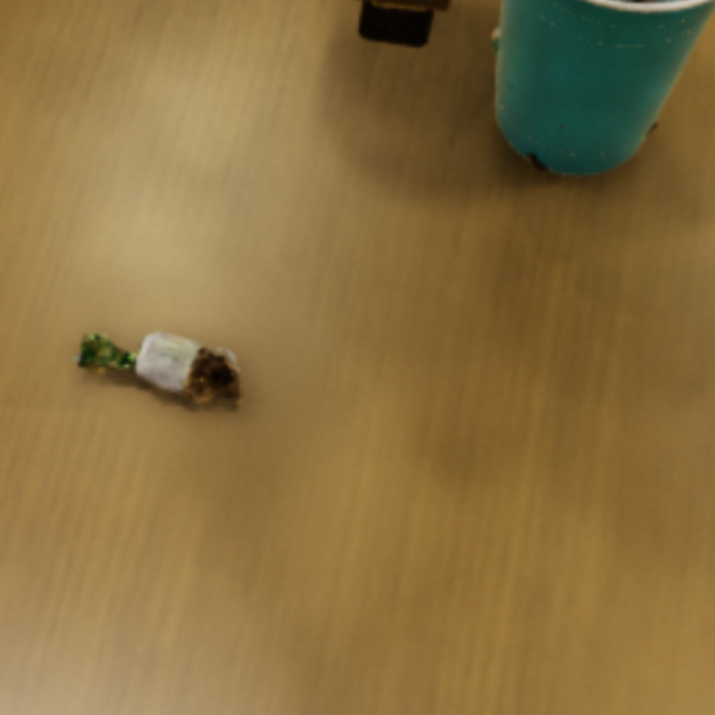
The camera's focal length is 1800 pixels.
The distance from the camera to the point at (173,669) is 59 cm.
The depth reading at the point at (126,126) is 70 cm.
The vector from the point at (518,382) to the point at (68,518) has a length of 17 cm.
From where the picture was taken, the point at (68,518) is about 62 cm away.
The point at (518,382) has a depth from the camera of 66 cm.
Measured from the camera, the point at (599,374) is 66 cm away.
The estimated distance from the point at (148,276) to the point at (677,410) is 20 cm.
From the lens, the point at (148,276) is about 67 cm away.
